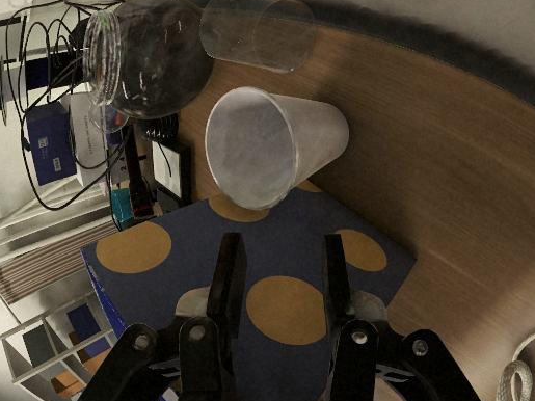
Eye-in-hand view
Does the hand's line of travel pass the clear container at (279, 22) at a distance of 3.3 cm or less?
No.
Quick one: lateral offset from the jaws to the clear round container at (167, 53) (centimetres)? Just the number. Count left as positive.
13.2
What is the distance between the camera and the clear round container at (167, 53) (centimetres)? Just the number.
24.5
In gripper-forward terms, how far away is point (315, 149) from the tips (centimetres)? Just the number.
9.9
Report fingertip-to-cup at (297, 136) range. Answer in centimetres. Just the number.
8.5
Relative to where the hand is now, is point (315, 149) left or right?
right
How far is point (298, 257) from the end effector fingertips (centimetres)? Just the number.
8.7
